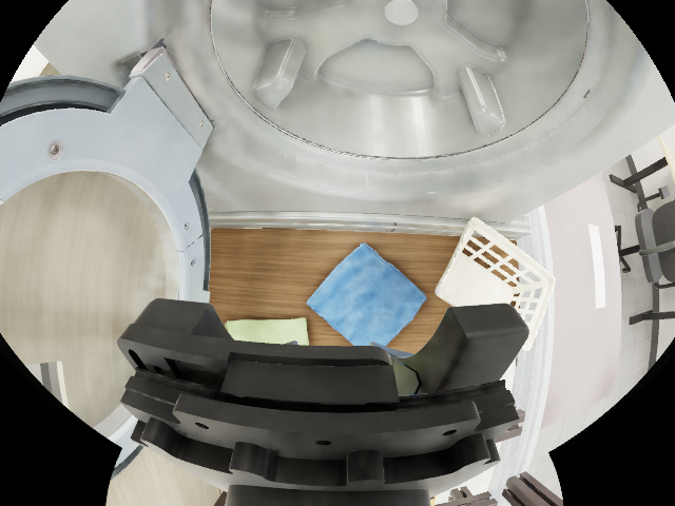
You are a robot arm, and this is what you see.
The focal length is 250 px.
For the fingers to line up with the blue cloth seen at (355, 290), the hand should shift 2.3 centimetres right.
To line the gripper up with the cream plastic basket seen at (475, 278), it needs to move 18.3 centimetres right.
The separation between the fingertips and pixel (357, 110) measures 22.0 centimetres.
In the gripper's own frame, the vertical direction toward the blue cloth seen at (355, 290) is down.
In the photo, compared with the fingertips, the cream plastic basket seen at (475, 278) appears higher.
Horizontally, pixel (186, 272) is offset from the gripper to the left.
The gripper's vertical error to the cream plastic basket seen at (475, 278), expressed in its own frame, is 4.4 centimetres down.
